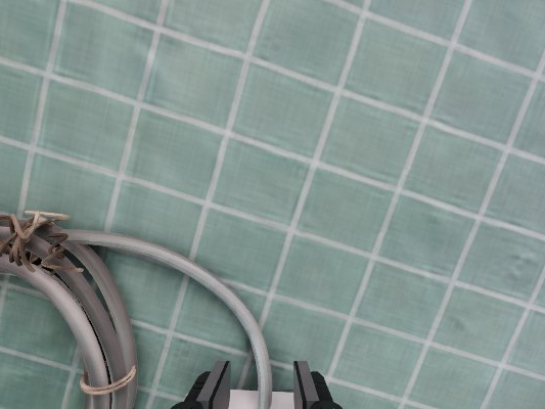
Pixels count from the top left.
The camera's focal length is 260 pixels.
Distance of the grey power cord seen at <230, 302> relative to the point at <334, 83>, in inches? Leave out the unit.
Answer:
5.0
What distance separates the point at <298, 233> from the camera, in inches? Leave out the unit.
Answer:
5.6
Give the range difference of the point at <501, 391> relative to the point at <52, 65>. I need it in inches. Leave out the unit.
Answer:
0.8
